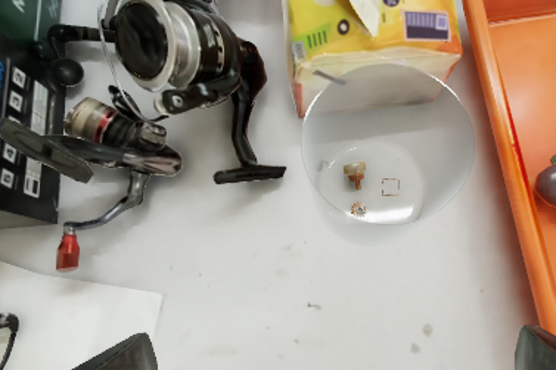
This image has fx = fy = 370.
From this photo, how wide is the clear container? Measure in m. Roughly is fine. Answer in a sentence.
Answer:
I'd put it at 0.09 metres.
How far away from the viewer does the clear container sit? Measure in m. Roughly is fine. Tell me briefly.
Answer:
0.24 metres.
